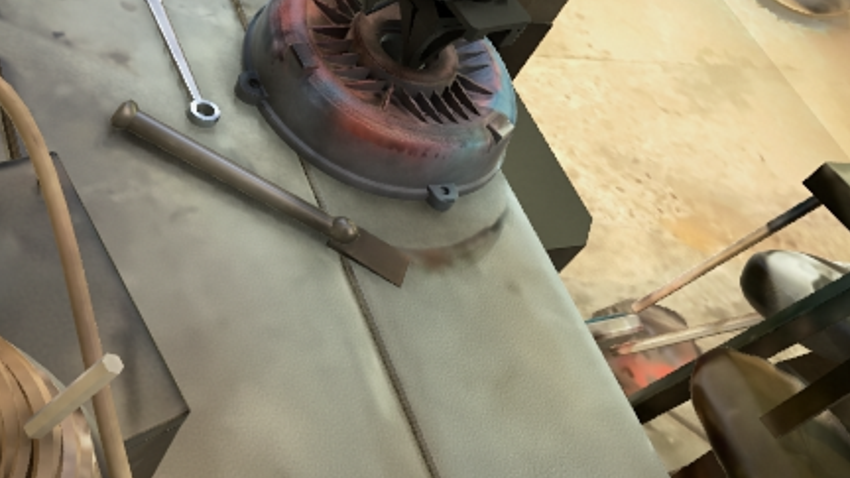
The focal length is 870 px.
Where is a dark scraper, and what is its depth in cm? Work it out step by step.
Location: (160, 134)
Edges: (118, 109), (405, 271)
Size in the image = √((405 - 118)² + (271 - 109)²) = 330 px
Real size ≈ 22.0 cm
Distance = focal length × real size / size in the image = 870 × 22.0 / 330 = 58.0 cm
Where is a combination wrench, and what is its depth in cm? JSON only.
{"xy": [213, 113], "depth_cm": 61.9}
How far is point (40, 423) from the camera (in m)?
0.218
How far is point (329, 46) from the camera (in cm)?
66.1
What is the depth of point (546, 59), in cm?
258.1
